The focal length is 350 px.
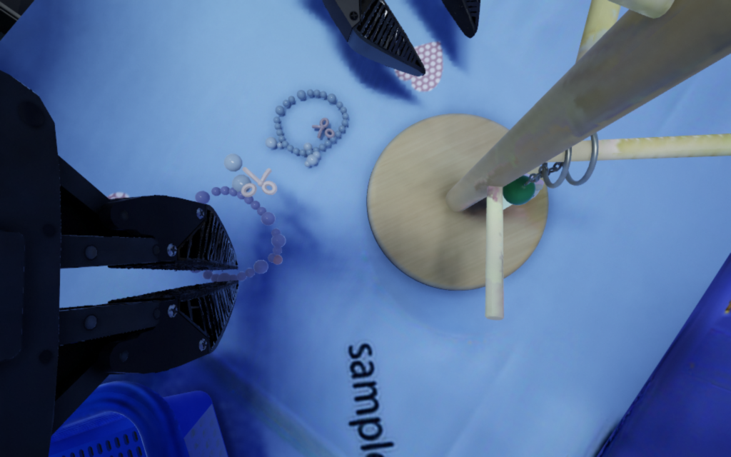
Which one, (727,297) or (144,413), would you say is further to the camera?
(727,297)

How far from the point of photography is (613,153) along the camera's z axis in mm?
126

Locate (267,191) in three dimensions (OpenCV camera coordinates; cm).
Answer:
(-5.4, -2.0, 19.0)

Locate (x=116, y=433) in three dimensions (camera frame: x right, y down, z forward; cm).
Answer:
(-19.5, 16.1, 27.1)

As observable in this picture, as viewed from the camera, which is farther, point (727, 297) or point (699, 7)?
point (727, 297)

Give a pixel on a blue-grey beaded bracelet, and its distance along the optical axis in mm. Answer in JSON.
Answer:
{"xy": [313, 154], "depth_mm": 283}

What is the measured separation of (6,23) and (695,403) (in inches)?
27.84

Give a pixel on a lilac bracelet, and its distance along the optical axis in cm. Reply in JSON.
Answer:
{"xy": [244, 182], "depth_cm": 19.3}

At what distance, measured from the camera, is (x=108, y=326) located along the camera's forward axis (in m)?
0.10

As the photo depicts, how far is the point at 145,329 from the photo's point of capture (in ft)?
0.37

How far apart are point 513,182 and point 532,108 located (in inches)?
2.57

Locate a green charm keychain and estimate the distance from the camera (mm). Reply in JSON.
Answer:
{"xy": [525, 191], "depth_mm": 173}

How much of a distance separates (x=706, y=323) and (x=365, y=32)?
1.060 ft

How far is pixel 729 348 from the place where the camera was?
0.751ft

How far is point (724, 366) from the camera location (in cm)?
22.3

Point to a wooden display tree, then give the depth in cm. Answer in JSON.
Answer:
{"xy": [435, 214], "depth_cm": 27.1}

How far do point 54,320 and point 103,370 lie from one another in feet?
0.13

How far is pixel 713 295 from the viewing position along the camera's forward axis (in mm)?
267

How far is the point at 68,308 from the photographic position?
0.356 feet

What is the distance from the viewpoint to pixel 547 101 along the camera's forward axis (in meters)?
0.10

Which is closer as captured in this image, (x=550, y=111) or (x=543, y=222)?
(x=550, y=111)
